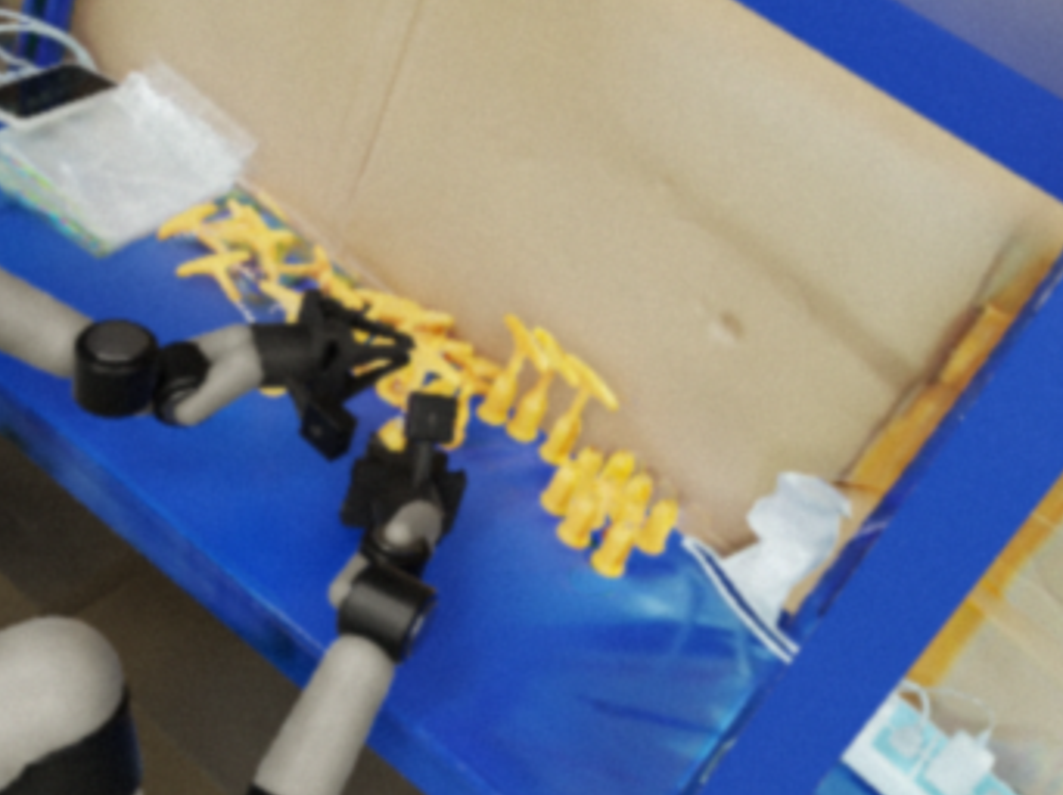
Before the grasp: does the clear plastic bag at x=172, y=169 fit within a 0.2 m grip aperture? Answer: No.
Which of these is closer to the viewer: the clear plastic bag at x=172, y=169 or the white plastic bag at x=784, y=557? Answer: white plastic bag
Estimate how far from the lens the phone is. Answer in metres. Number only. Answer: 1.52
